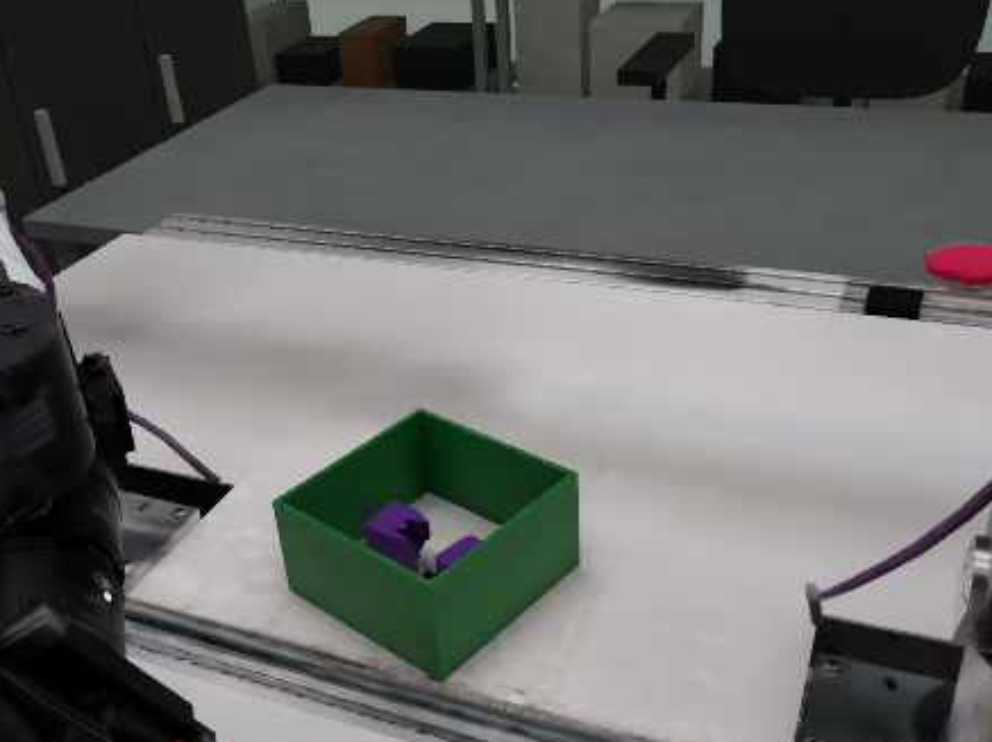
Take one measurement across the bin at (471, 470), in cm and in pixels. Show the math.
Actual span ~ 15.4 cm
Edges: (331, 614), (522, 449)
Apparent span = sqrt((522 - 331)**2 + (614 - 449)**2) = 252 px
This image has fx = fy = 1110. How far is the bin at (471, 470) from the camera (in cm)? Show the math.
Distance from the camera = focal length * actual span / apparent span = 1110 * 15.4 / 252 = 67.8 cm
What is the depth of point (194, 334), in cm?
102.7
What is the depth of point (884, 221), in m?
1.18
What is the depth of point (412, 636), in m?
0.62
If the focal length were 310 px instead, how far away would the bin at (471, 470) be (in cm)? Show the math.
Distance from the camera = focal length * actual span / apparent span = 310 * 15.4 / 252 = 18.9 cm
